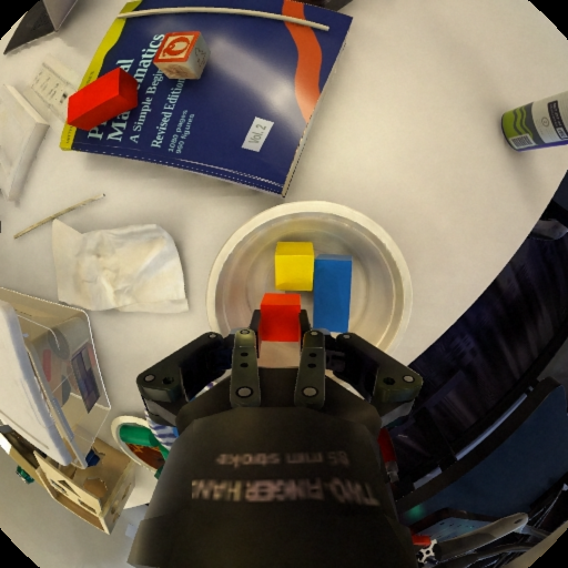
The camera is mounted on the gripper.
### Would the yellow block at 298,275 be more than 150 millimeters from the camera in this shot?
Yes

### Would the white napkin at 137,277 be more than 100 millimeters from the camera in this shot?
Yes

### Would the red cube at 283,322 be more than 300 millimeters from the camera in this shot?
No

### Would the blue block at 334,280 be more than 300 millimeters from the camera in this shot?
No

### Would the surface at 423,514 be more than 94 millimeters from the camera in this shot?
Yes

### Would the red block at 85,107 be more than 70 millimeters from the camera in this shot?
Yes

